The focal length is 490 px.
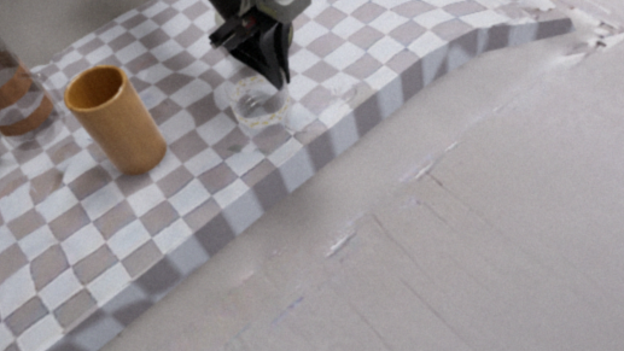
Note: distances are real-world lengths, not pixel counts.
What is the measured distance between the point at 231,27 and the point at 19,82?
0.939 feet

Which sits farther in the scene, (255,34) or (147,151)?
(147,151)

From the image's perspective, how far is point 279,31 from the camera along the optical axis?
54.7 centimetres

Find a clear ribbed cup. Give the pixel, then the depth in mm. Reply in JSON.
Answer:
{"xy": [272, 105], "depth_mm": 566}

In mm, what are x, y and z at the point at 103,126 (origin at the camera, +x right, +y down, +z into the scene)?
(-226, -53, 526)

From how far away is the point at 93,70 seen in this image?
546mm

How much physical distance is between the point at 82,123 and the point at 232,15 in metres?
0.201

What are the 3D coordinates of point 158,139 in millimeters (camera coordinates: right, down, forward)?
(-188, -44, 598)

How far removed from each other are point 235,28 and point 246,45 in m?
0.041

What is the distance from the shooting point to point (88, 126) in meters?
0.527

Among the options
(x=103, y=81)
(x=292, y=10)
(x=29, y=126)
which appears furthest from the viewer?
(x=29, y=126)

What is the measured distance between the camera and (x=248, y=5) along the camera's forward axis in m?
0.465

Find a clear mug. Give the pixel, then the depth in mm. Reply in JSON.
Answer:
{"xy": [12, 94], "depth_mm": 587}

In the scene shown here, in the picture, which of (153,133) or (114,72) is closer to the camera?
(114,72)

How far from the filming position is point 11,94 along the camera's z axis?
58.6 cm

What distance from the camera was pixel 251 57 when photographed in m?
0.564

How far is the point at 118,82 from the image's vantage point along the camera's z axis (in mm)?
561

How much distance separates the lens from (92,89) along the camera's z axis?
22.07 inches

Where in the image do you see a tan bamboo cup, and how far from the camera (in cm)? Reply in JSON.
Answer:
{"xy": [105, 94], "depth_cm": 57.5}
